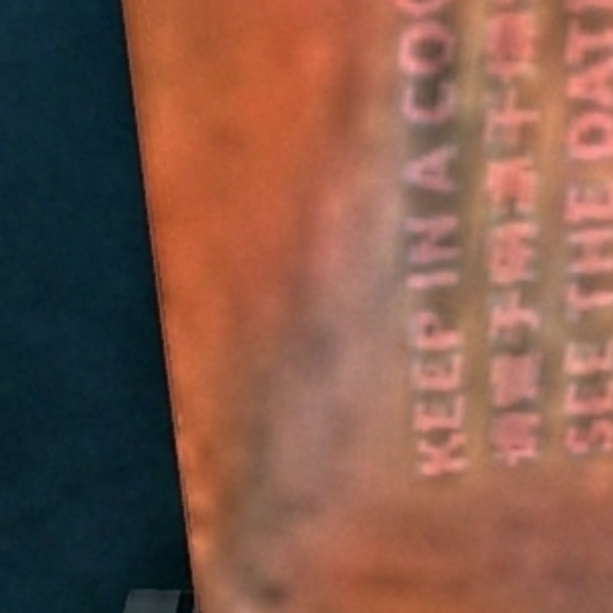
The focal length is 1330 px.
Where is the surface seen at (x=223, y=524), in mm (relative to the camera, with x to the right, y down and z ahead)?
(-6, 17, 101)

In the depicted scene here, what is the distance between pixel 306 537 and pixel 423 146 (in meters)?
0.032

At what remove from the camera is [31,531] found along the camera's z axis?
161 mm

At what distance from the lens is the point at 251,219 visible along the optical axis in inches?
3.64

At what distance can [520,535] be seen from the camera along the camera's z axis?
101 mm

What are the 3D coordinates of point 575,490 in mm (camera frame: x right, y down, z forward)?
(20, 14, 99)

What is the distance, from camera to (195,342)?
9.6cm

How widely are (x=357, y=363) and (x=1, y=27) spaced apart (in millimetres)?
64

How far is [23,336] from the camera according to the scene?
0.151 meters

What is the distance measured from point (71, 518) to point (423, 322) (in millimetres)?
79

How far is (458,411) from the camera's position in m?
0.097

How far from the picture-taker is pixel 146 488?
15.8 centimetres

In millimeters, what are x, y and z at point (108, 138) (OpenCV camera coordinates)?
(-21, -18, 143)

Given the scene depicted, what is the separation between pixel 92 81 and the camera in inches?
5.53

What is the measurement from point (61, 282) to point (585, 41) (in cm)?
7.8

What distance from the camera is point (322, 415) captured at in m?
0.098
